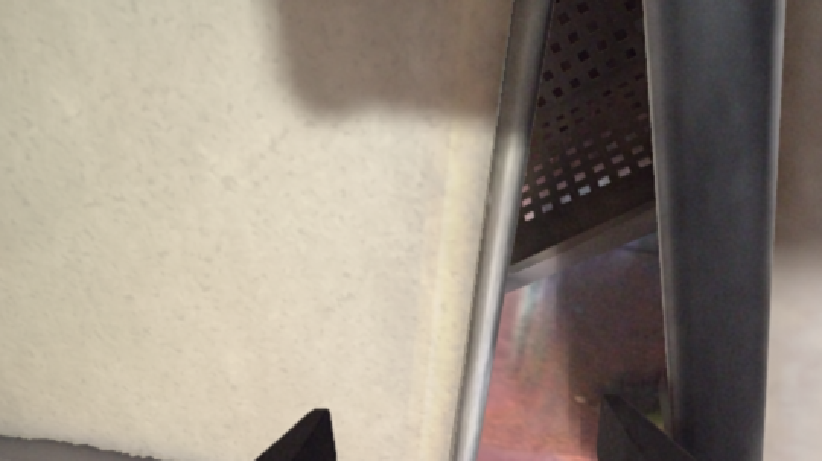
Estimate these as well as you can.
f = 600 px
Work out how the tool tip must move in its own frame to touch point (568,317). 8.4 cm to the right; 20.1 cm down; 33.4 cm forward.
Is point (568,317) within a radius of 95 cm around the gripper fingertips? Yes.
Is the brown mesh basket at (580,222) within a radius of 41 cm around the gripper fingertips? Yes.
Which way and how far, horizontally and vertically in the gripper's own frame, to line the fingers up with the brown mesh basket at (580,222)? 6.1 cm to the right; 5.5 cm down.
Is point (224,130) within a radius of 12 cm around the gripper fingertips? No.
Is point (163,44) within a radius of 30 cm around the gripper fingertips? Yes.
